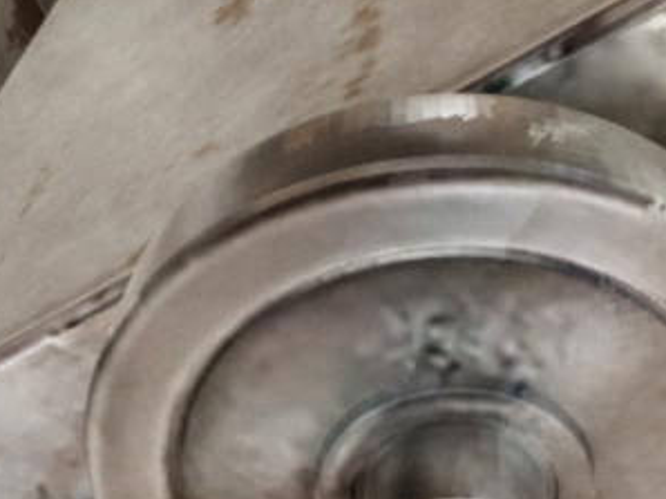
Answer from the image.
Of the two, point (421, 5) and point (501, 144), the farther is point (421, 5).
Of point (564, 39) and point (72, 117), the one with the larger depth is point (72, 117).
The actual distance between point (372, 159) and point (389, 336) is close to 2.4 centimeters.
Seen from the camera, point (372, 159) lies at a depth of 11.8 centimeters.
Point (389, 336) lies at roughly 13.0 centimeters from the camera.
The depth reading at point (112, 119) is 24.5 centimeters.
